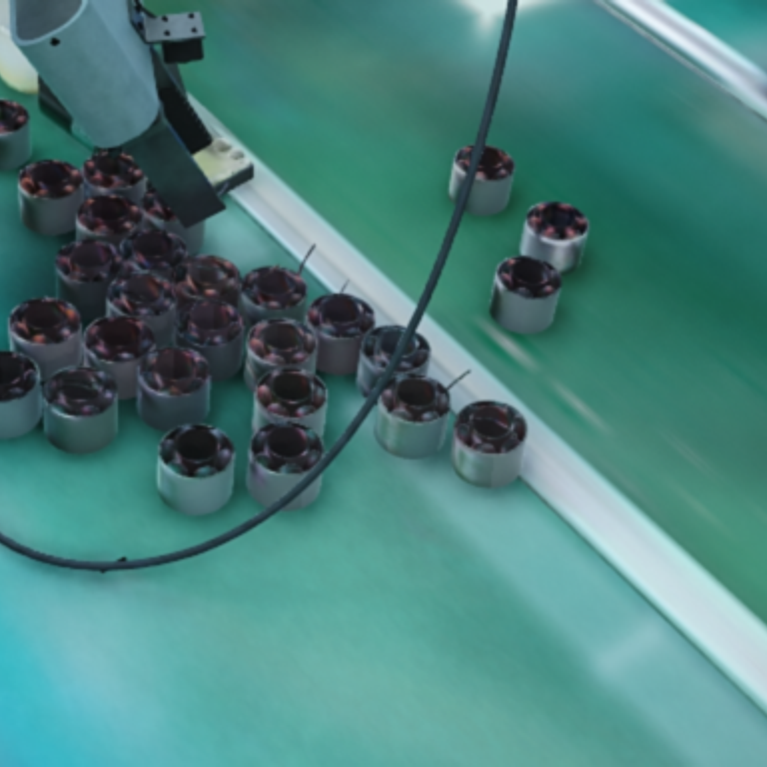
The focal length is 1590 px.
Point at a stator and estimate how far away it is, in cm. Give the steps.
Location: (42, 200)
Opposite edges: (50, 159), (50, 235)
Apparent size = 235 − 159 = 76 px
Physical size ≈ 5.3 cm
Distance = focal length × physical size ÷ apparent size = 1590 × 5.3 ÷ 76 = 110.9 cm
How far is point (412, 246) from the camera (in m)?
1.140
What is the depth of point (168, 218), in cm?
109.0
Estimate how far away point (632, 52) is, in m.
1.353
